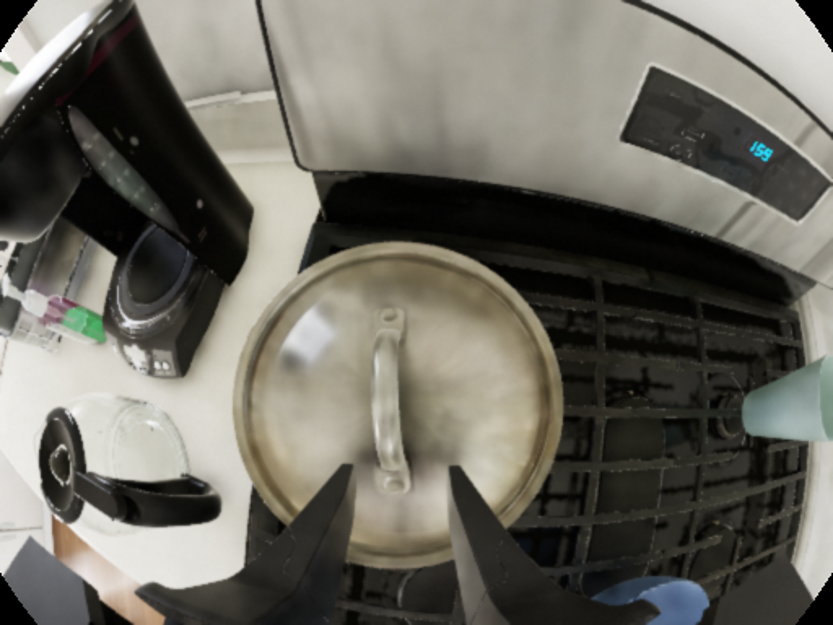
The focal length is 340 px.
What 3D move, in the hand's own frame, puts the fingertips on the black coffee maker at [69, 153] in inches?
9.3 left, 5.8 up, 3.1 forward
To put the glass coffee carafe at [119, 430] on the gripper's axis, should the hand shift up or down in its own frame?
down
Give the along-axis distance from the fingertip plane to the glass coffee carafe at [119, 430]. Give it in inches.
2.8
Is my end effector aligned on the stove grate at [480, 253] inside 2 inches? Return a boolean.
false
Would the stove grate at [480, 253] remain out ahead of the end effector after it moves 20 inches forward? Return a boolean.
false
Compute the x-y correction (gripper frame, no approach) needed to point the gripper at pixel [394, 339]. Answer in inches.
0.2 left, 1.0 up
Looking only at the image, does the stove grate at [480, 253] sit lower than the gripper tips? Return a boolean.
false
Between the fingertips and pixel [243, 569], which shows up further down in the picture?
pixel [243, 569]
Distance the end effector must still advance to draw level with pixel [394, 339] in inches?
2.2
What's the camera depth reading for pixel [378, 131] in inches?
8.7
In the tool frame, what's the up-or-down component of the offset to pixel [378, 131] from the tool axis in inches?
5.2 up
